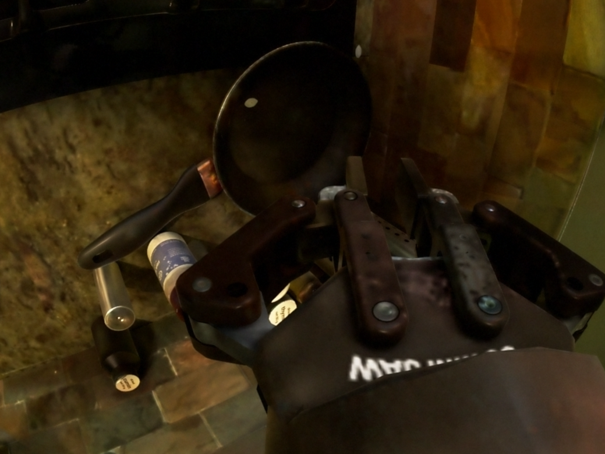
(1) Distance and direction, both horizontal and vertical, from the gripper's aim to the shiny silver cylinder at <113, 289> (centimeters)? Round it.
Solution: 22 cm left, 14 cm down.
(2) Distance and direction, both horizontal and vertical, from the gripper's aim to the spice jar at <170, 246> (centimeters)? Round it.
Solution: 18 cm left, 13 cm down.
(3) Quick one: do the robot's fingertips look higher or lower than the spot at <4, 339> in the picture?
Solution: Higher.
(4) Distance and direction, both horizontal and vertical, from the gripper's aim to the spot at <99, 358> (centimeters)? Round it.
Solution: 27 cm left, 22 cm down.
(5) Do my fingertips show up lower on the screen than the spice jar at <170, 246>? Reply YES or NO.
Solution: NO.
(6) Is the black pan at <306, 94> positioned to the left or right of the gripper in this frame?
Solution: Left.
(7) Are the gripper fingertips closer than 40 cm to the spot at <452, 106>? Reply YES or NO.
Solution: YES.
